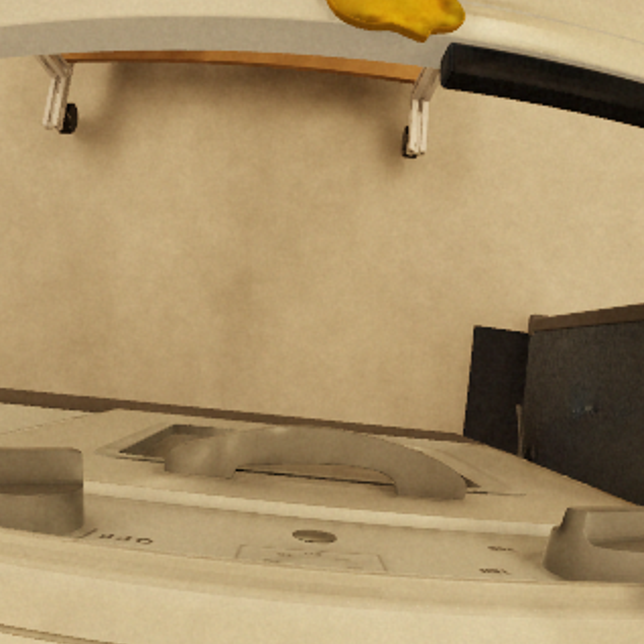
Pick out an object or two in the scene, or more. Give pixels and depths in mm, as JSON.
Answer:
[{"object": "oven door", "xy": [183, 472], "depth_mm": 257}]

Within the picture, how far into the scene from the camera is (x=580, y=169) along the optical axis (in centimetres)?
83.8

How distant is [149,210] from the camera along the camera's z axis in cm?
80.0

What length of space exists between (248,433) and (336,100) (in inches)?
25.94

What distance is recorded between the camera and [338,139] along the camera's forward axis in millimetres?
821

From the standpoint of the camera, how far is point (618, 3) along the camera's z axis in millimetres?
866

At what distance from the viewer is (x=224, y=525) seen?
19.9cm

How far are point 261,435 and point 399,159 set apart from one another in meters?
0.631

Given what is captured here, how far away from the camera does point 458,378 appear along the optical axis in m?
0.806

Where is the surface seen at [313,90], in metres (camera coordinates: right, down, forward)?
(-0.008, -0.304, 0.824)

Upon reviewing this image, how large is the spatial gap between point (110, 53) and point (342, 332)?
44.3 centimetres

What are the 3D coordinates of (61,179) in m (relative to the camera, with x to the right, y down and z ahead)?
(-0.334, -0.194, 0.797)

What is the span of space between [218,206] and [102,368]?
0.249 metres

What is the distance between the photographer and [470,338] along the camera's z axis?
0.811 m

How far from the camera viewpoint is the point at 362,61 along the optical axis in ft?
2.398
